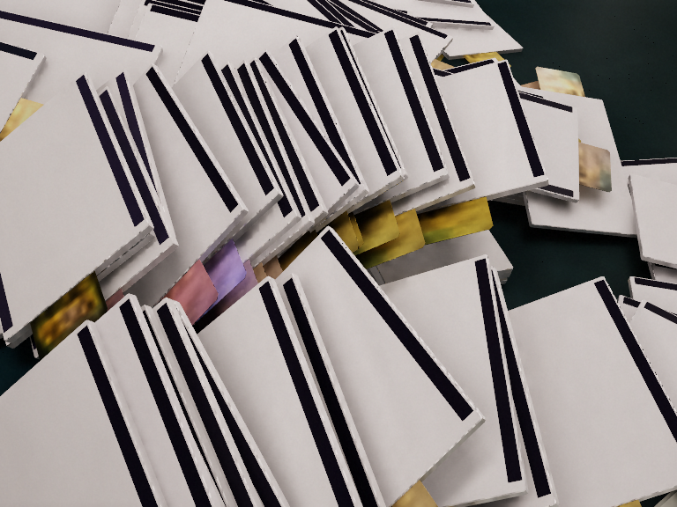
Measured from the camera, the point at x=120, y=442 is 145 mm away.
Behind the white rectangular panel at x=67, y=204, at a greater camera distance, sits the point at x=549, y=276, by 58 mm.
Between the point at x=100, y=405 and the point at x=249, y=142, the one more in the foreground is the point at x=100, y=405.
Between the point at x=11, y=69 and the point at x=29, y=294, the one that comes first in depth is the point at x=29, y=294.
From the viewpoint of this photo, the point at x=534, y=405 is 194 mm away.
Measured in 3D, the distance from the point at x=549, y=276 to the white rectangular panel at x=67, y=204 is 151 mm.
